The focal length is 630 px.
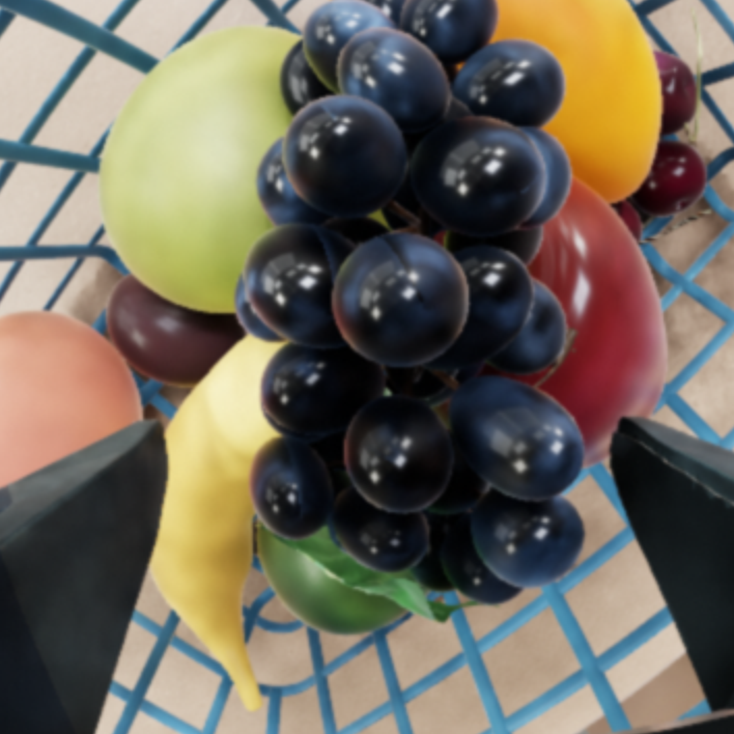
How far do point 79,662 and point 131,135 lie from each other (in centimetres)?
10.0

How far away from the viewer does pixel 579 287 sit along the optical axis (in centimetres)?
12.7

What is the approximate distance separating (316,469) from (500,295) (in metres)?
0.041

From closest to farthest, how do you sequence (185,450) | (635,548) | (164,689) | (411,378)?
1. (411,378)
2. (185,450)
3. (635,548)
4. (164,689)

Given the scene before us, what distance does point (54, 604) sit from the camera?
65 millimetres

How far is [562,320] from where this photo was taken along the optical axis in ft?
0.339

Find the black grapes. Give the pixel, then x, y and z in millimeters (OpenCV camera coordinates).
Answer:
(378, 295), at (1, -8, 69)

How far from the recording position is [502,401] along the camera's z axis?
0.295 ft

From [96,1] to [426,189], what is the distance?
154 mm

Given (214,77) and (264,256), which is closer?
(264,256)

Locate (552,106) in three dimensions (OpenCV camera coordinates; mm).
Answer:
(32, -44, 99)

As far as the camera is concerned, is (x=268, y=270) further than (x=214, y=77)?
No

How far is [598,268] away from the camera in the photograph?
0.419 feet

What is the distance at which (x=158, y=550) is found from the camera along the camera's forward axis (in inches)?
7.50

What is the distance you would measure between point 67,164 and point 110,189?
0.080 feet

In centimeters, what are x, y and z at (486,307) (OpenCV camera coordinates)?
(1.7, -0.8, 8.8)

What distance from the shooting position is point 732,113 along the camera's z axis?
182 mm

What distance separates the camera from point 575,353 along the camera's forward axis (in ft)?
0.421
